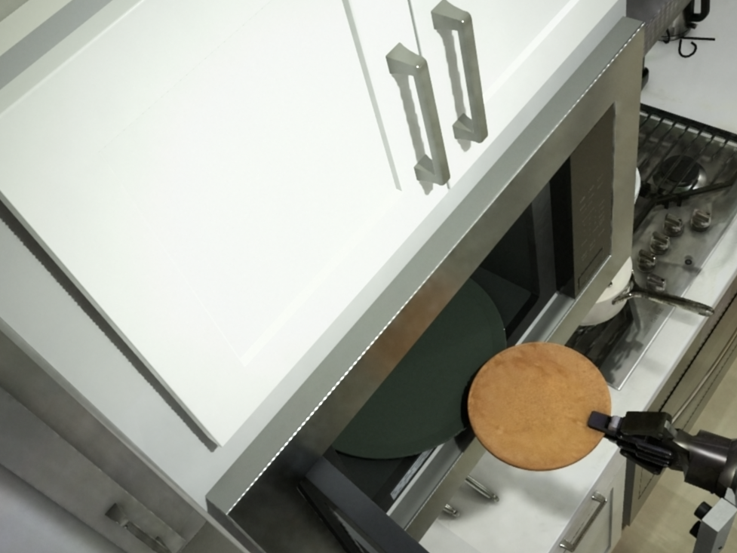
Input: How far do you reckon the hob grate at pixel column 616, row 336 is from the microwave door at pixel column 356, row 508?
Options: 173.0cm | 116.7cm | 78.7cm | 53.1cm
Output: 116.7cm
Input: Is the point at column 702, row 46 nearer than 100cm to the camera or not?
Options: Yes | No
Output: No
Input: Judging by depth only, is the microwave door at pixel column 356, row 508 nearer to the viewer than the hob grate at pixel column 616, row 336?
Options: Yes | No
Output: Yes
